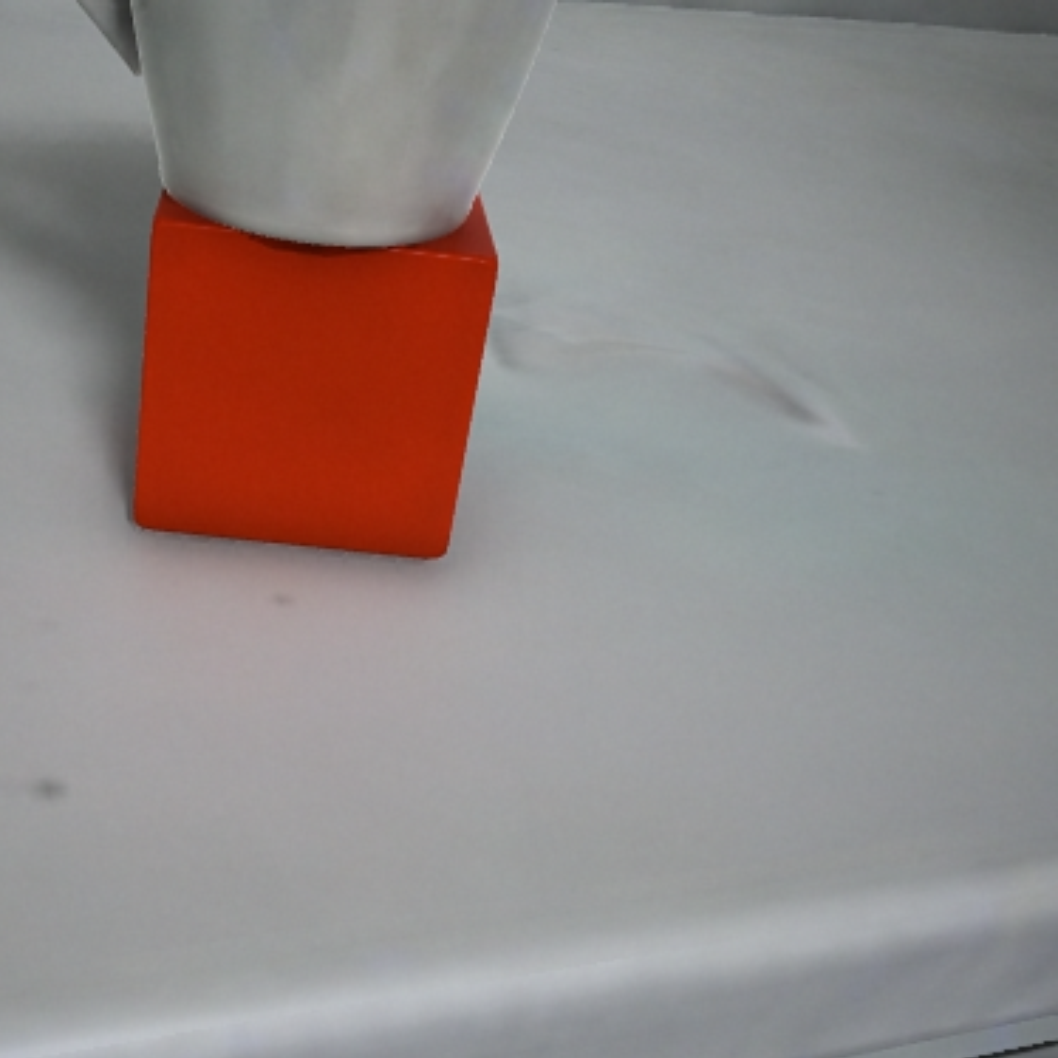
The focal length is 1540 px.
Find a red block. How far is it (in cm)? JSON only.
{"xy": [323, 403], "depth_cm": 22.9}
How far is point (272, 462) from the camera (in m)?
0.234
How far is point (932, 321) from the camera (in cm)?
38.0
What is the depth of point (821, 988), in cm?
18.6
